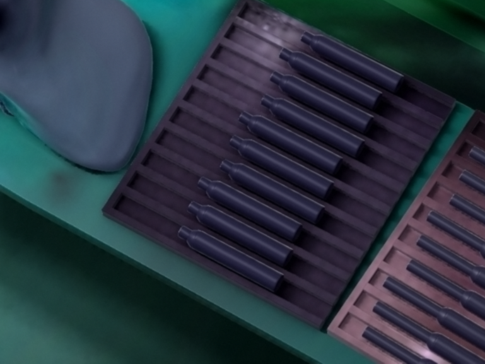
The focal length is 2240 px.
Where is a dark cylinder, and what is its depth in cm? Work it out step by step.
Pixel: (211, 244)
Opposite edges: (179, 230), (280, 284)
Apparent size = sqrt((280 - 179)**2 + (284 - 230)**2) = 115 px
Real size ~ 15.4 cm
Distance from the camera = focal length * real size / apparent size = 2240 * 15.4 / 115 = 300.0 cm
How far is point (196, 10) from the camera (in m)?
3.109
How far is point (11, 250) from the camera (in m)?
3.770
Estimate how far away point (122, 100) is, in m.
3.000
